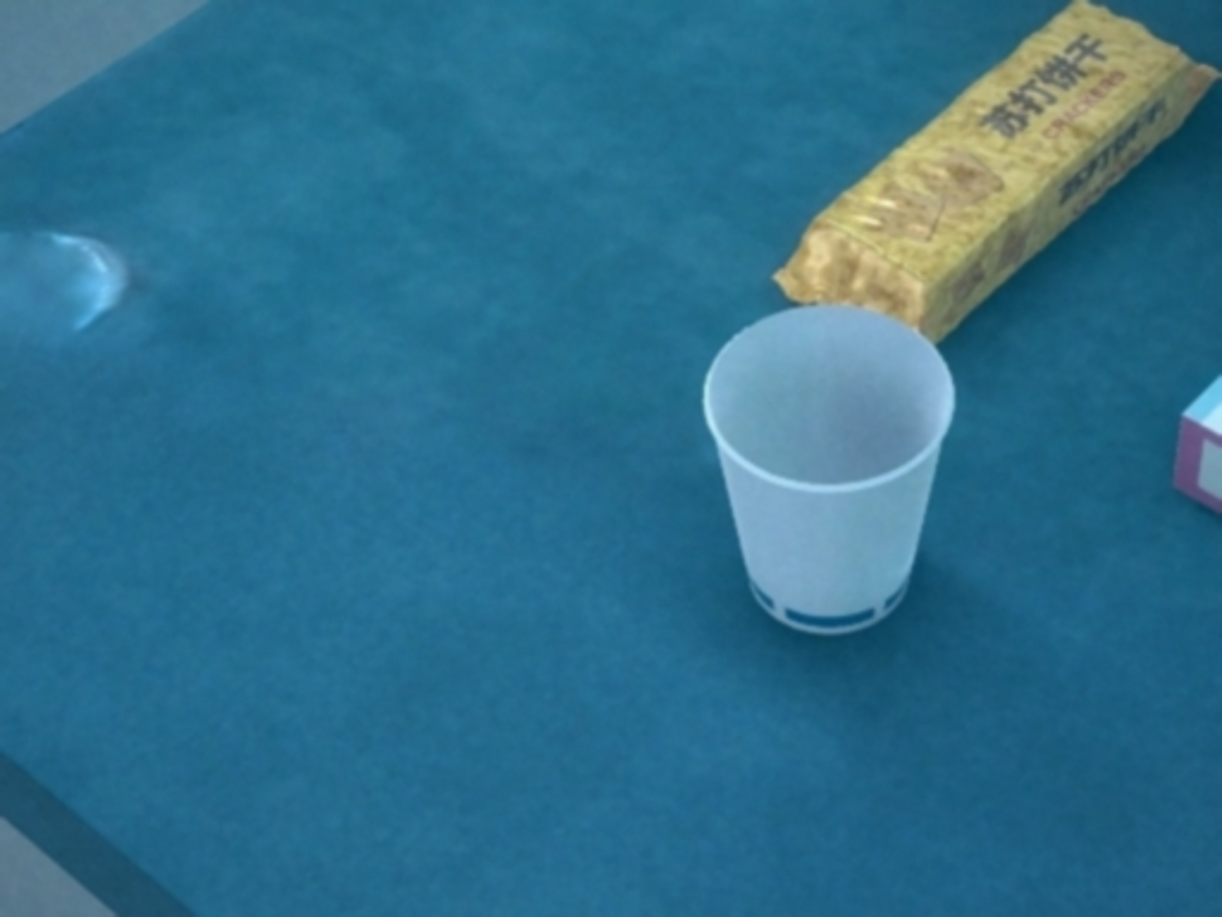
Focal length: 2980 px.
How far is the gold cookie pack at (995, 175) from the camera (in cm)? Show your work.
True size ~ 6.3 cm
Endpoints: (940, 114), (1052, 239)
Apparent size = sqrt((1052 - 940)**2 + (239 - 114)**2) = 168 px
Distance from the camera = focal length * true size / apparent size = 2980 * 6.3 / 168 = 111.8 cm
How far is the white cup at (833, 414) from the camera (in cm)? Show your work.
True size ~ 11.1 cm
Endpoints: (804, 305), (886, 615)
Apparent size = sqrt((886 - 804)**2 + (615 - 305)**2) = 321 px
Distance from the camera = focal length * true size / apparent size = 2980 * 11.1 / 321 = 103.0 cm
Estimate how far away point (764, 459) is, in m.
1.027
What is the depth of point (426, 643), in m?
1.026
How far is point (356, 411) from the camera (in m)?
1.097
